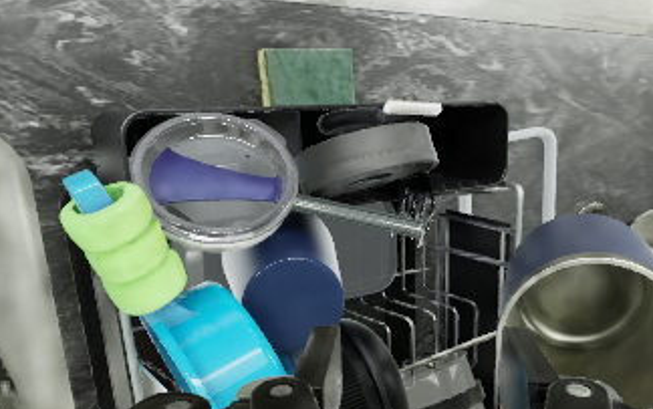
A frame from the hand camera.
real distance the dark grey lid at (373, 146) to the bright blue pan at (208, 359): 13.6 centimetres.
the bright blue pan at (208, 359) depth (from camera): 27.8 centimetres.
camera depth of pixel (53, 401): 58.1 centimetres.
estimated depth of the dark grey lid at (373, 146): 30.4 centimetres.
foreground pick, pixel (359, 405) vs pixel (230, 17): Pixel (359, 405).
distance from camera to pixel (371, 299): 55.5 centimetres.
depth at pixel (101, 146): 35.7 centimetres.
